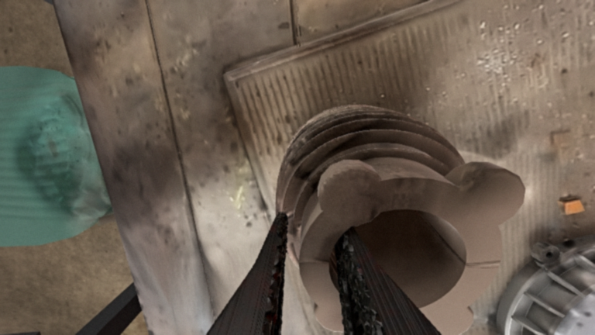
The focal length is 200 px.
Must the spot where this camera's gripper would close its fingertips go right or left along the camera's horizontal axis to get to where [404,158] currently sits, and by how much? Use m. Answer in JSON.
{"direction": "right", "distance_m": 0.047}

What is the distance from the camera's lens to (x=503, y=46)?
0.183 metres

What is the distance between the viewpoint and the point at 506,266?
0.730ft

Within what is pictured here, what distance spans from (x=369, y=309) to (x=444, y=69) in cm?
21.5

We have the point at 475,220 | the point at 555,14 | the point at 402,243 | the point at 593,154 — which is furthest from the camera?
the point at 593,154

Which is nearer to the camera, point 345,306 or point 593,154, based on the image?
point 345,306

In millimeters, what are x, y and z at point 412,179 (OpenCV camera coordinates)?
(44, 5, 78)

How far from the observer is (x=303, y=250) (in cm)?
9.3

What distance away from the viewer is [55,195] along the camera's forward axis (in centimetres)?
40.2

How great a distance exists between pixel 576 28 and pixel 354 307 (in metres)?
0.300

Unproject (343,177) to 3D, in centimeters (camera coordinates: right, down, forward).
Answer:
(1.8, 0.4, 8.0)

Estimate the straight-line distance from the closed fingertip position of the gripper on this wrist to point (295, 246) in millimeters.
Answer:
27

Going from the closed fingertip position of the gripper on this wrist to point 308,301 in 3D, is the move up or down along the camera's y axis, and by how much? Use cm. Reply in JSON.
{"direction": "down", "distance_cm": 12.7}

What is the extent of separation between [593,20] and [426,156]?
0.241 meters

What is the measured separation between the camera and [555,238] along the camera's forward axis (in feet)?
0.707

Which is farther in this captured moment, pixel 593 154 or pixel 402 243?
pixel 593 154

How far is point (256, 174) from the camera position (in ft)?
0.688

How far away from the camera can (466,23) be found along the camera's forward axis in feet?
0.592

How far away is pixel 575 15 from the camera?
0.582 feet

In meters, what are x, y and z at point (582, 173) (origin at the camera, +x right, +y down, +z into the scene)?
(0.282, 0.006, 0.202)

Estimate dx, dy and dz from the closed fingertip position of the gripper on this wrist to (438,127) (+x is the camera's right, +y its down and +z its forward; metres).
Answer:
(0.129, -0.066, 0.087)

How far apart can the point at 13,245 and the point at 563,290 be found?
900 millimetres

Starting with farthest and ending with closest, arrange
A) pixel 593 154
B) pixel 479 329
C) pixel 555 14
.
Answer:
1. pixel 479 329
2. pixel 593 154
3. pixel 555 14

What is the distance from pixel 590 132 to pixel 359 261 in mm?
292

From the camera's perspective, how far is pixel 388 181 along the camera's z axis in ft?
0.260

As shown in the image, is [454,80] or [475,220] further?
[454,80]

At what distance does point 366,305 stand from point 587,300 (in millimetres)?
280
